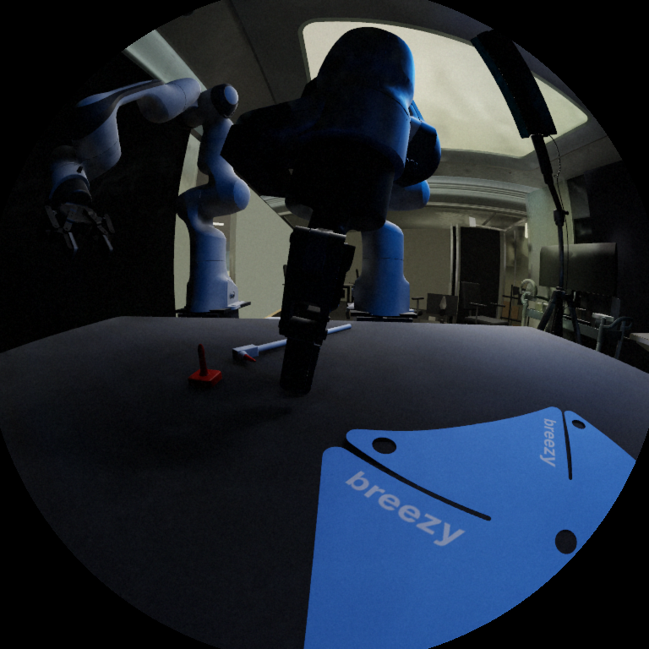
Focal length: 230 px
Compute the depth of the white stick at (246, 350) in camera coordinates.
A) 0.252 m B) 0.531 m C) 0.174 m D) 0.366 m
A
Measured from the camera, is the red peg at (201, 375) farther than the light stand at (555, 319)?
A) No B) Yes
A
How far does the point at (227, 314) lie from the point of view of this shot?
A) 0.637 m B) 0.381 m
A
Okay, how far behind the point at (335, 473) does the point at (125, 226) sit?
A) 0.944 m B) 1.755 m
A
Find the distance between the point at (317, 504) and the camera.
A) 0.080 m B) 0.141 m C) 0.046 m D) 0.248 m
A
Depth estimate for the point at (384, 108), please.
A) 0.055 m B) 0.104 m
B
